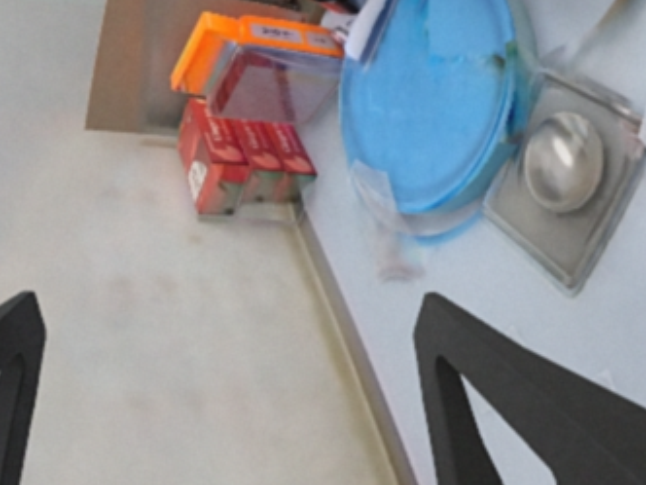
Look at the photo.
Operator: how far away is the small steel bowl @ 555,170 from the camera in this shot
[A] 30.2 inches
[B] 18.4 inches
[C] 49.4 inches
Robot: [B]
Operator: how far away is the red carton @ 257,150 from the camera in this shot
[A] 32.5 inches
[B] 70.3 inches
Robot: [A]
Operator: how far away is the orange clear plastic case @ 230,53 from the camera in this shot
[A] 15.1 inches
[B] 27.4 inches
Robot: [B]
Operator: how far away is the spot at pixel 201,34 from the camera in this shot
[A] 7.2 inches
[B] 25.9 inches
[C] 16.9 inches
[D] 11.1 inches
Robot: [B]
